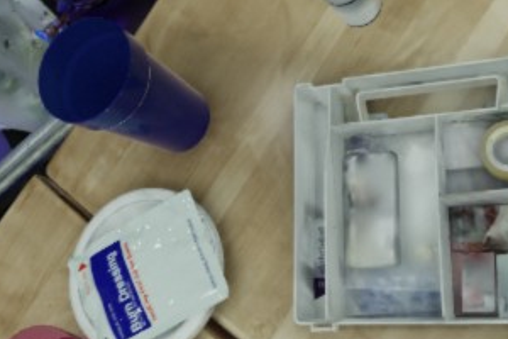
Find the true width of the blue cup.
3.1 inches
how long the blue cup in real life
6.2 inches
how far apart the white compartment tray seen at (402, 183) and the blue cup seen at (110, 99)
10.7 inches
